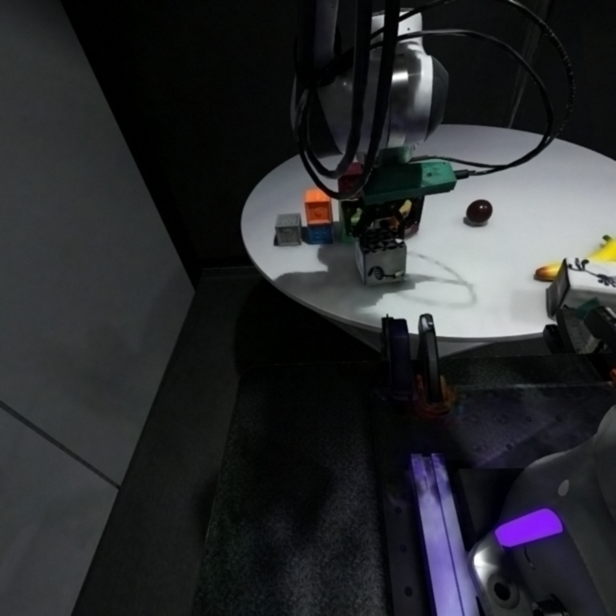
[request] How far does the blue cube seen at x=322, y=237 lie from the point of view of this shot? Don't use digits.
[reply] Seven hundred ninety-nine millimetres
[request] Camera-to-grey cube seen at x=285, y=227 range? Don't use digits.
[reply] Seven hundred eighty-five millimetres
[request] Please report how much more distance separates the camera from the dark red toy plum seen at x=474, y=211 than from the square plush toy seen at x=387, y=263. Don't use digits.
[reply] One hundred nine millimetres
[request] Depth check: is the orange cube seen at x=320, y=212 in front of pixel x=525, y=499 from the camera's point of view?
[reply] No
[request] the depth at pixel x=205, y=368? Don't use digits.
[reply] One thousand five hundred sixteen millimetres
[request] Depth to pixel x=468, y=590, please. Don't use digits.
[reply] Two hundred twenty-four millimetres
